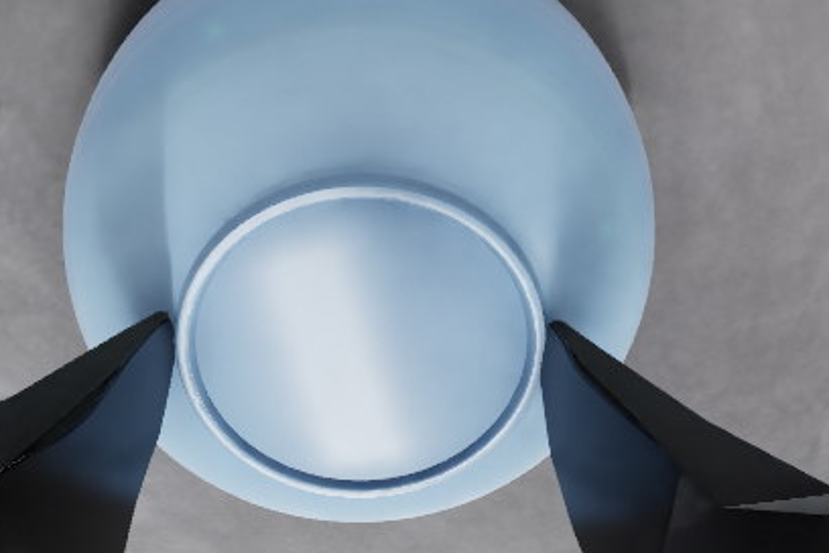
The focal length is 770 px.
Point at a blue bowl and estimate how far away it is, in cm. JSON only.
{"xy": [356, 82], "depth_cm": 11.6}
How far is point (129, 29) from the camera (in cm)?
16.9
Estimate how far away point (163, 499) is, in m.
0.224
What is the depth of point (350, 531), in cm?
22.8
